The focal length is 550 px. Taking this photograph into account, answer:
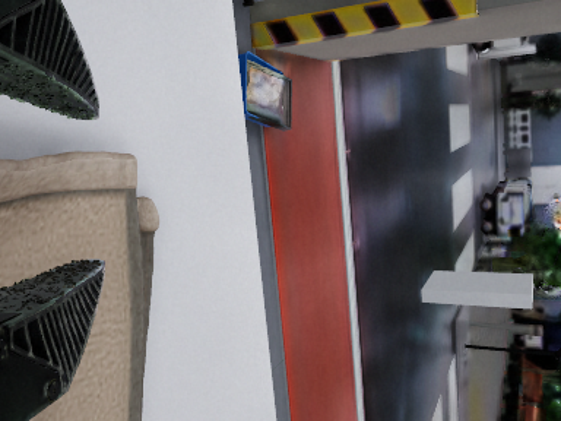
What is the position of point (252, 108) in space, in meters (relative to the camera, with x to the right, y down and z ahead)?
(-0.098, -0.350, 1.902)

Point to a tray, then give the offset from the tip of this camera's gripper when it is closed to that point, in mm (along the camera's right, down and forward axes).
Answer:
[266, 114], offset (20, -331, 1743)

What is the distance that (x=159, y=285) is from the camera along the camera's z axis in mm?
298

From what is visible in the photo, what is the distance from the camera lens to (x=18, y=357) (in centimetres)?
13.5

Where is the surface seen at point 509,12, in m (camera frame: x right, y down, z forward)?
(0.744, -0.645, 1.742)

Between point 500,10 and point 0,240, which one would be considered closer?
point 0,240

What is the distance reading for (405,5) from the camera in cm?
176.0

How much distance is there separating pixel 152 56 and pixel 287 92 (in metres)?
1.758

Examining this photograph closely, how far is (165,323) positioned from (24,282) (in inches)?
5.20

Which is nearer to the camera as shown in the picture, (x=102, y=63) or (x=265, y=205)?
(x=102, y=63)

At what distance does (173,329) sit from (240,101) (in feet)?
0.516

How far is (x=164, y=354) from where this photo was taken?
0.301 m

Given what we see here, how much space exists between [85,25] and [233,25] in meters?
0.131

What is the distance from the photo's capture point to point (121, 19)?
0.274 metres

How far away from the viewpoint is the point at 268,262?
2.120 m

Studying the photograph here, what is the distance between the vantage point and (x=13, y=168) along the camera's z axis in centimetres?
18.7

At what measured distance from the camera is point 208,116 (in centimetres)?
33.9

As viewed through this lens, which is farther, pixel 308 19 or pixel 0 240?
pixel 308 19
